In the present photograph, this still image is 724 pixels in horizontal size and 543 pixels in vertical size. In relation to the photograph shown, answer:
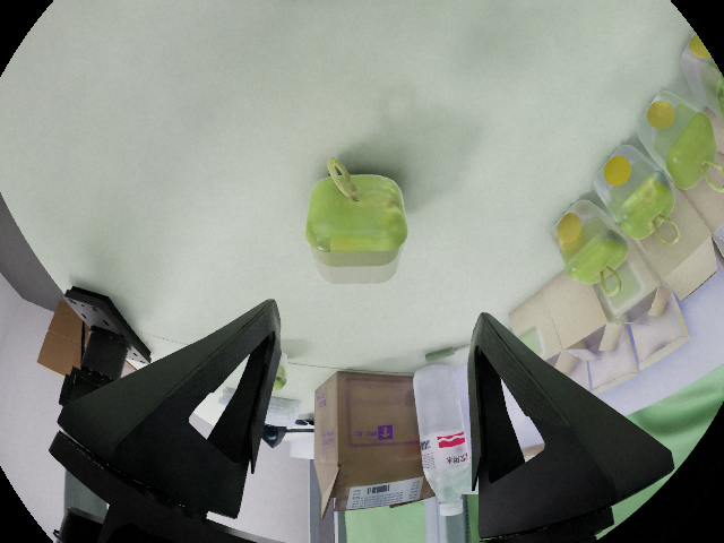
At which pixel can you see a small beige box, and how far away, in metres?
(600,339), 0.196 metres

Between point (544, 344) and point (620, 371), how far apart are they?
0.080m

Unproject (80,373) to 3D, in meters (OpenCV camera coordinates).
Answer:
(-0.345, 0.126, 0.208)

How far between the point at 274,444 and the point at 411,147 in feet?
2.851

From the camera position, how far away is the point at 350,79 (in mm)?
100

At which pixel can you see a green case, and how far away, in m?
(372, 226), 0.114 m

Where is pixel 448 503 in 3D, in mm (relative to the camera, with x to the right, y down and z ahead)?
(112, 300, 267)

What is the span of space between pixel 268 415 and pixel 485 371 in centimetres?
56.1

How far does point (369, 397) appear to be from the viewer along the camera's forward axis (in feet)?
1.244

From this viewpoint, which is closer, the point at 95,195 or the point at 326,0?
the point at 326,0

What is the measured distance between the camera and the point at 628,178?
0.342ft

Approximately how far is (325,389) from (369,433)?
111 millimetres

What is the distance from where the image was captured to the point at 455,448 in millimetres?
301

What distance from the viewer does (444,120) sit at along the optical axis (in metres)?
0.116

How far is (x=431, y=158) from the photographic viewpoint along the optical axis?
13.3 cm

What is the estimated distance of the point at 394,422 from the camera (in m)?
0.368

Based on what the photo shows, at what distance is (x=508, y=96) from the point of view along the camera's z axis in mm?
103

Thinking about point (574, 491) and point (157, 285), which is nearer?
point (574, 491)

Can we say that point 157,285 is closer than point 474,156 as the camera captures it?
No
